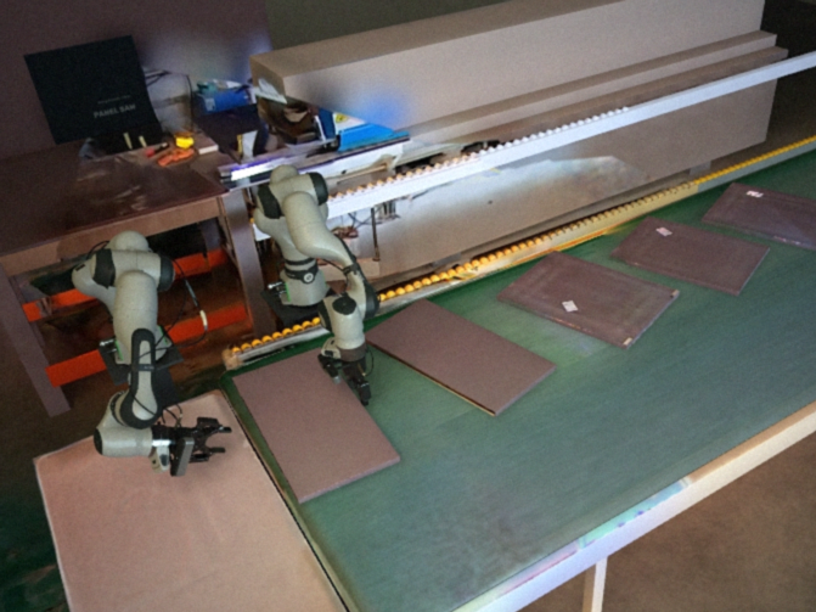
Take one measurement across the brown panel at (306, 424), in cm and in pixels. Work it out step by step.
Physical span ≈ 30.7 cm
Edge pixels: (267, 446), (356, 397)
Span in pixels = sqrt((356 - 267)^2 + (446 - 397)^2) = 102 px
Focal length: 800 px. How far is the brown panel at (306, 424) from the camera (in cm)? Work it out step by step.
Distance = focal length * physical span / span in pixels = 800 * 30.7 / 102 = 240.8 cm
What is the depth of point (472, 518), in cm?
208.3
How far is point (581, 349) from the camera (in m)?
2.643
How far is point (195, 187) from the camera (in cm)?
368.7
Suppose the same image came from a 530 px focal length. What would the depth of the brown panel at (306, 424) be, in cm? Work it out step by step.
Distance = focal length * physical span / span in pixels = 530 * 30.7 / 102 = 159.5 cm
